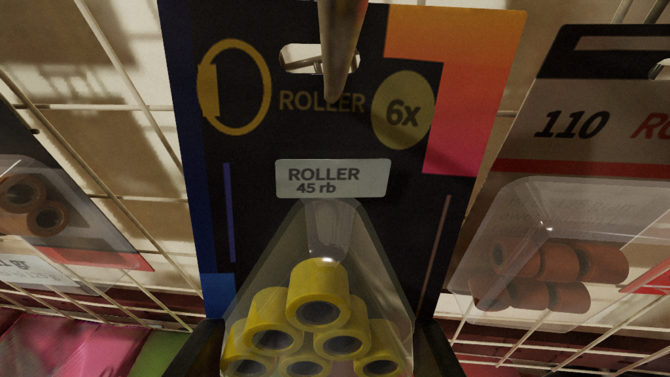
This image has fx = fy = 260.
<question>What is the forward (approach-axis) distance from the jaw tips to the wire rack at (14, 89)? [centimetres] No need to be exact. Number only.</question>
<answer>2</answer>
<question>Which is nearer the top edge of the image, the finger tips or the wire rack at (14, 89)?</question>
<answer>the wire rack at (14, 89)</answer>
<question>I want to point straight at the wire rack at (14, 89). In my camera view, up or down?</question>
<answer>up</answer>
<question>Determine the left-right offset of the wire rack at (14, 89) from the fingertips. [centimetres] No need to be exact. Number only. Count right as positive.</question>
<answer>-11</answer>
